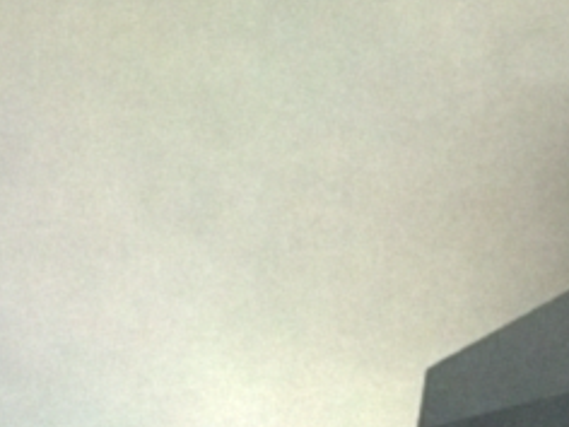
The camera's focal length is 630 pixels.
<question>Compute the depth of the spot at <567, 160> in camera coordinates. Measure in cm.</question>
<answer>22 centimetres</answer>
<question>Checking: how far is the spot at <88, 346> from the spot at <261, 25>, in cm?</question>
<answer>19 centimetres</answer>
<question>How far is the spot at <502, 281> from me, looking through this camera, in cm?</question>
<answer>25 centimetres</answer>
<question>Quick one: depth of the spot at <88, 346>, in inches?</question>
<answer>14 inches</answer>
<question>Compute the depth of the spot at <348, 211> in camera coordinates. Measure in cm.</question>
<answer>28 centimetres</answer>
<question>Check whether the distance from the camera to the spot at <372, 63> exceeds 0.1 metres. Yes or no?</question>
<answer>Yes</answer>
